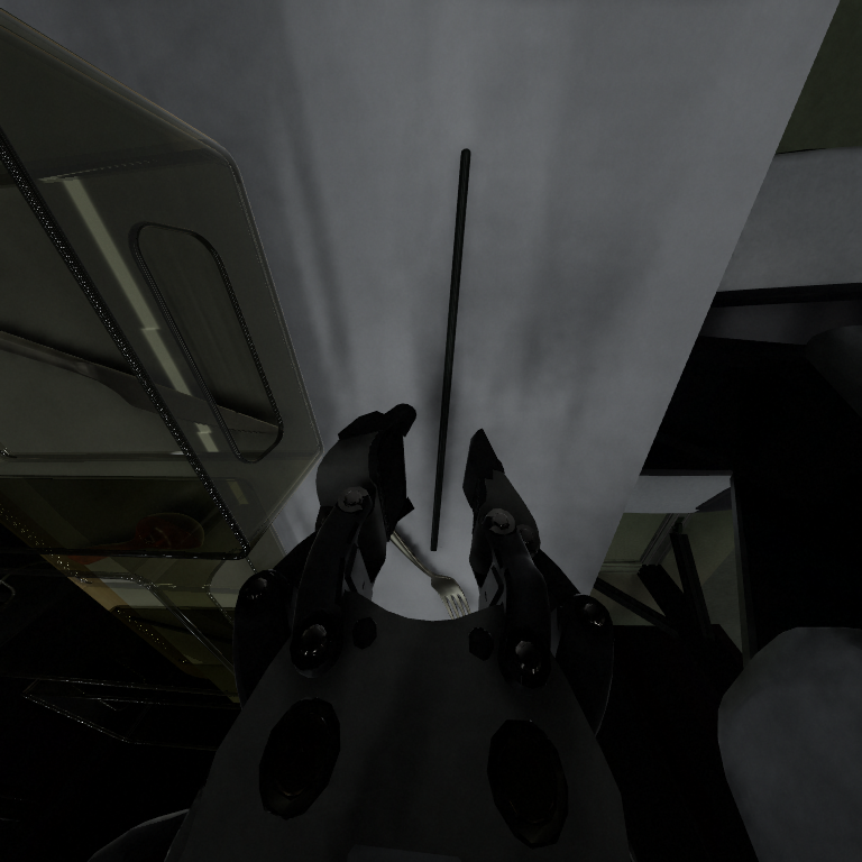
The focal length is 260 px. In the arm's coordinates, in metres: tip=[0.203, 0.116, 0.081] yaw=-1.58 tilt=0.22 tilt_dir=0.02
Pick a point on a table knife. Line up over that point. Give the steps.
Table knife: pixel (56, 359)
Going straight down, the gripper lands at: (442, 418)
Gap right in the image ≈ -0.219 m
Gap up in the image ≈ 0.025 m
Image right, in the arm's axes = (cos(yaw), sin(yaw)) = (cos(-1.58), sin(-1.58)) = (-0.009, -1.000)
Image up, in the arm's axes = (-sin(yaw), cos(yaw)) = (1.000, -0.009)
Move = gap right × image right + gap up × image up = -0.219 × (-0.009, -1.000) + 0.025 × (1.000, -0.009) = (0.027, 0.219) m
Goal = tip + move = (0.203, 0.116) + (0.027, 0.219) = (0.230, 0.335) m
Distance to move = √(0.027² + 0.219²) = 0.221 m
Lined up before the move (within 0.02 m)? 0.221 ≥ 0.02, so no
